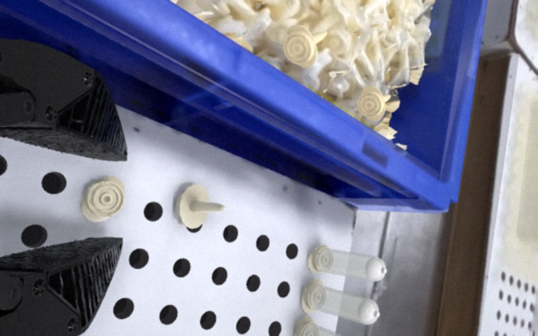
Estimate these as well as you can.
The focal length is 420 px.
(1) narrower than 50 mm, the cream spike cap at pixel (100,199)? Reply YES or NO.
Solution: YES.
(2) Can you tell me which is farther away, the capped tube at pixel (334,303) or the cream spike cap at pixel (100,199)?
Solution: capped tube
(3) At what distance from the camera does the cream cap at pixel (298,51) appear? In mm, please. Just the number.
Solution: 222
